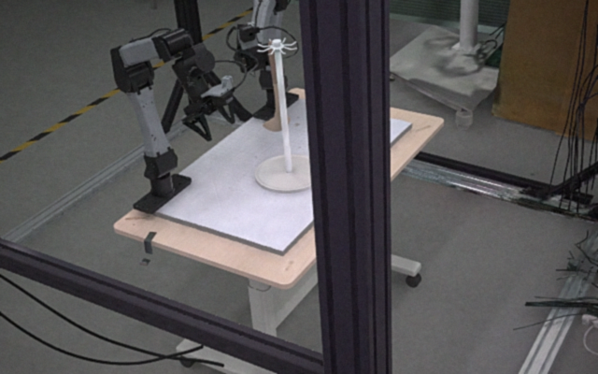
Of the two, the white hook stand located at (286, 168) and the spot at pixel (519, 108), the one nearest the camera is the white hook stand located at (286, 168).
In terms of distance to the camera, between the spot at pixel (567, 237) and the spot at pixel (187, 149) the larger belongs to the spot at pixel (187, 149).
Depth-wise, of the spot at pixel (201, 139) and the spot at pixel (533, 303), the nearer is the spot at pixel (533, 303).
